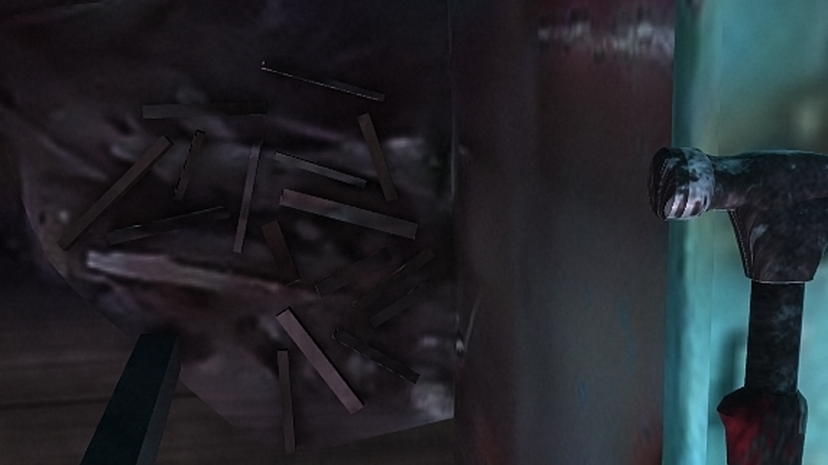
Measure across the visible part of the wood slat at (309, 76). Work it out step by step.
Physical span ~ 13.6 cm
Edges: (263, 64), (384, 98)
Apparent span = sqrt((384 - 263)**2 + (98 - 64)**2) = 126 px
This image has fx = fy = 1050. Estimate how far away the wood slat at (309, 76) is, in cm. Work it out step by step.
Depth = focal length * physical span / apparent span = 1050 * 13.6 / 126 = 113.3 cm
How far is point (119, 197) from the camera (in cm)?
112.8
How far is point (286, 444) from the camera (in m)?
1.246
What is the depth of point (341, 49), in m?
1.143
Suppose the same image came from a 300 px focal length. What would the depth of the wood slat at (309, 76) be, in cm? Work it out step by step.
Depth = focal length * physical span / apparent span = 300 * 13.6 / 126 = 32.4 cm
